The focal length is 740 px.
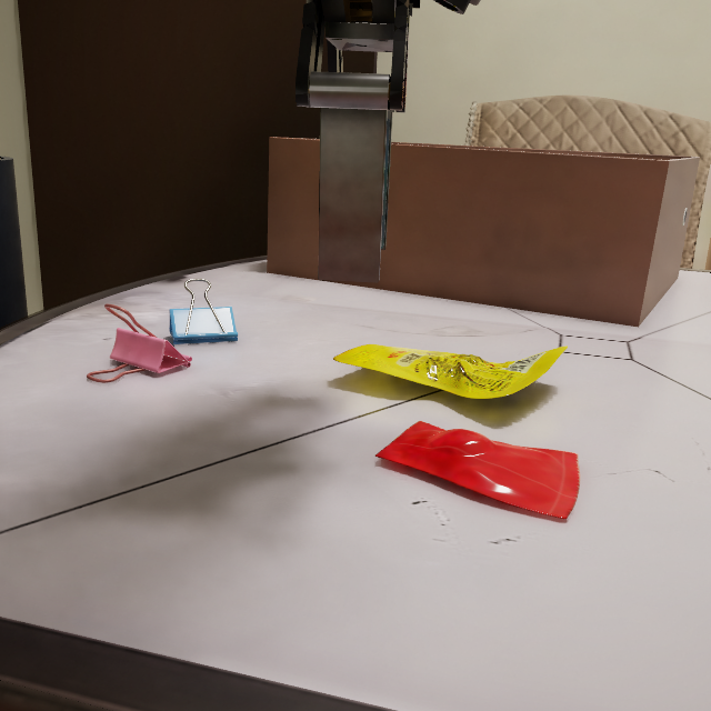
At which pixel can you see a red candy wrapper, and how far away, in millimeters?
(449, 461), 296 millimeters

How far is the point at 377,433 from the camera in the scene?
1.115 feet

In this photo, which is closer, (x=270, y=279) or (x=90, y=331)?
(x=90, y=331)

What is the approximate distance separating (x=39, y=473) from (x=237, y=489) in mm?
78

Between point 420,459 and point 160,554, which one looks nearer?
point 160,554

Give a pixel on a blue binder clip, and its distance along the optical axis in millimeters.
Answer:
(187,330), 465 millimeters

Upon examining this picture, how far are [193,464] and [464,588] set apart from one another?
127 millimetres

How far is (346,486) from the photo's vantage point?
0.29 metres

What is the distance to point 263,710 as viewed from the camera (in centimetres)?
17.6

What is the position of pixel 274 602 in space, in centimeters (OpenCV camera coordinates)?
(-2.3, 7.2, 21.6)

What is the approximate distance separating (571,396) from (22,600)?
0.29 metres

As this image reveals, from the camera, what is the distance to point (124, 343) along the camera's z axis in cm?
41.9

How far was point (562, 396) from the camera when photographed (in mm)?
400

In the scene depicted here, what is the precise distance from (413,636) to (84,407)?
21.8cm

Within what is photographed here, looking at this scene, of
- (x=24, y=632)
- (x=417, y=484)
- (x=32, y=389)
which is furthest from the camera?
(x=32, y=389)

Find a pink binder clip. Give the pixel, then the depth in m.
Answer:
(143,358), 0.409 m

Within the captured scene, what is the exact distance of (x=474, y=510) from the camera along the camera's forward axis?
0.899 ft

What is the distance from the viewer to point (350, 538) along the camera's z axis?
0.25 m

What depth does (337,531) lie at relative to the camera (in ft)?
0.84

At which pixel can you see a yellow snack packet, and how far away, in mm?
[412, 364], 398 mm

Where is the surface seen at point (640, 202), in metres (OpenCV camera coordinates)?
(0.205, -0.110, 0.533)
